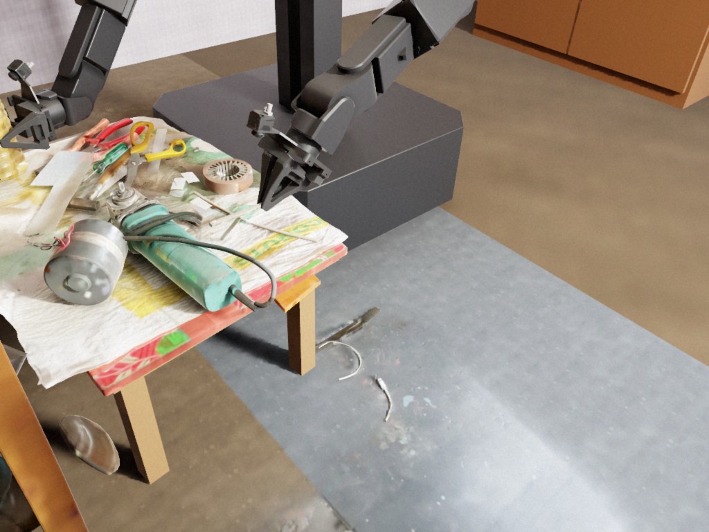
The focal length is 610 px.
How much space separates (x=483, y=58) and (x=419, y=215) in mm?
1312

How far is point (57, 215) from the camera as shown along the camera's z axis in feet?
3.298

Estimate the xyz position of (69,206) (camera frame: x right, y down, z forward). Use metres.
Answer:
(-0.489, -0.102, 1.041)

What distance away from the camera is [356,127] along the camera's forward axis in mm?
1455

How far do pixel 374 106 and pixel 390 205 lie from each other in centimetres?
29.0

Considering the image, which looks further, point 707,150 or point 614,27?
point 614,27

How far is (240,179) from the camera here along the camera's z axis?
1097 millimetres

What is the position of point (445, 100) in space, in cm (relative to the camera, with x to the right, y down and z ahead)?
(33.0, -59.9, 220.2)

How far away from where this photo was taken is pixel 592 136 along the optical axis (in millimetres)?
2016

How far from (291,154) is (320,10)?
312 millimetres

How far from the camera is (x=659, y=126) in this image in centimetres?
209.8

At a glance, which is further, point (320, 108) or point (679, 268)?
point (679, 268)

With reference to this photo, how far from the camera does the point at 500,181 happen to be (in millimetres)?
1768

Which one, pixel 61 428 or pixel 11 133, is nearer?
pixel 61 428

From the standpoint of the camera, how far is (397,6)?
3.054 ft

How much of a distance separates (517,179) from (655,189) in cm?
39.7

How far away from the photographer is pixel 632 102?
2253mm
